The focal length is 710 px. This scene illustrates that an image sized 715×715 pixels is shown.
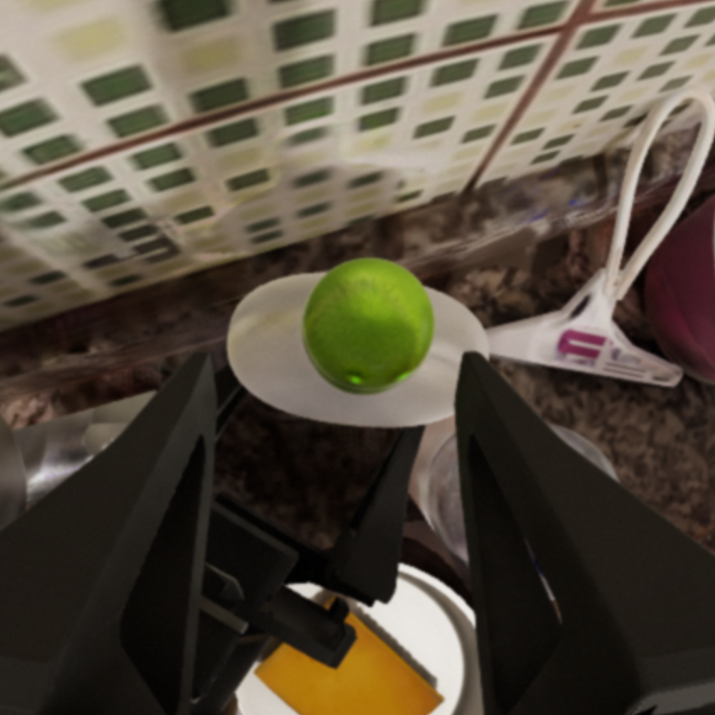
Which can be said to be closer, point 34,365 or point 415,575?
point 34,365

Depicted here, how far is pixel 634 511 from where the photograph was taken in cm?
7.8

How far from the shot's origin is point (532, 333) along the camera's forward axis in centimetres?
34.0

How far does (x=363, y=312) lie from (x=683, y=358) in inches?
11.16

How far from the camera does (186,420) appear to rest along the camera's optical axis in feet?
0.34

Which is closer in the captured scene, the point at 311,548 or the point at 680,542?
the point at 680,542

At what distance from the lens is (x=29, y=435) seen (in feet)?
0.59

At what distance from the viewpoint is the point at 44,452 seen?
17.6 cm

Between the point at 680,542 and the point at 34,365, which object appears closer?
the point at 680,542

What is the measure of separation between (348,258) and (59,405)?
0.613 ft

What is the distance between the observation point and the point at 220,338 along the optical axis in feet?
1.18

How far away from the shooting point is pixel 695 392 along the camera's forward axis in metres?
0.38

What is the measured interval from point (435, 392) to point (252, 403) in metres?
0.21

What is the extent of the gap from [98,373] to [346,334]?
0.857ft

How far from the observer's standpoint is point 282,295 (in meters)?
0.17

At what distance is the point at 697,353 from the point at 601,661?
30.7cm

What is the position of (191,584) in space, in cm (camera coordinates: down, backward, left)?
(3.8, -11.0, 2.7)

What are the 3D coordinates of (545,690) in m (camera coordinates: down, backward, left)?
(0.042, -0.080, -0.024)

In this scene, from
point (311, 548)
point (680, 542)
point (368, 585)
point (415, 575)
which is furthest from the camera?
point (415, 575)

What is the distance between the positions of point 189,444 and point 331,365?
1.30 inches

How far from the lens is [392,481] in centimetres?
24.6

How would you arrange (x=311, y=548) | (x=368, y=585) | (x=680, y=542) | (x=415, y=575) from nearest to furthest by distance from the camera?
(x=680, y=542)
(x=368, y=585)
(x=311, y=548)
(x=415, y=575)

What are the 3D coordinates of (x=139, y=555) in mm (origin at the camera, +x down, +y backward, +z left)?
(25, -81, 26)
